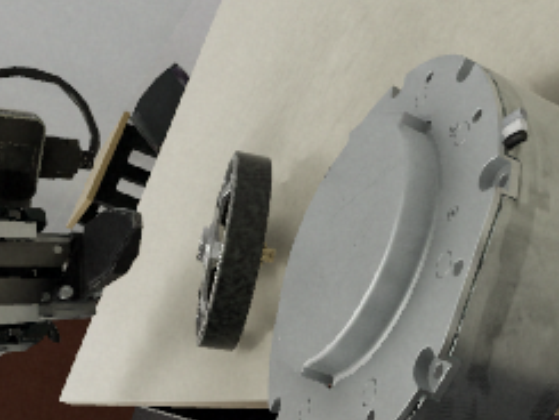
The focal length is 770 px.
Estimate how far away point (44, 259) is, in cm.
35.3
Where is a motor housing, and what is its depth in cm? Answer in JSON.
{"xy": [441, 284], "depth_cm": 13.4}
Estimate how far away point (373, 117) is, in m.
0.178
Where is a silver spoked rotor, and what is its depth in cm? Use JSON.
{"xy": [220, 325], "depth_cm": 30.3}
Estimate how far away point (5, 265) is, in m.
0.341
